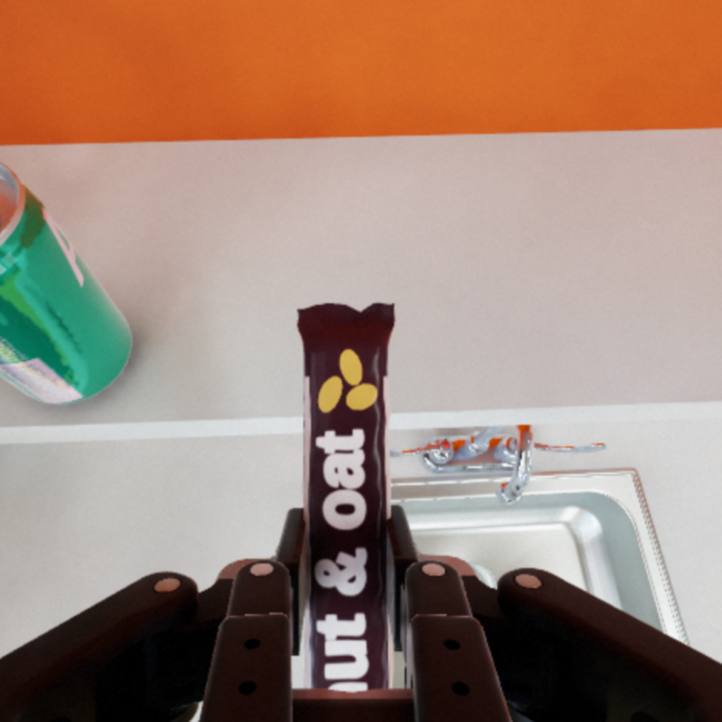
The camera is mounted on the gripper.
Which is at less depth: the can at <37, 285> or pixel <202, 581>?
can at <37, 285>
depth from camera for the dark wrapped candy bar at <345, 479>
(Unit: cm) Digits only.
14
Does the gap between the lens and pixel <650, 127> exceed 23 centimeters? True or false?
True
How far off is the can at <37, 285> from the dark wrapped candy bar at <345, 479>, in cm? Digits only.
13
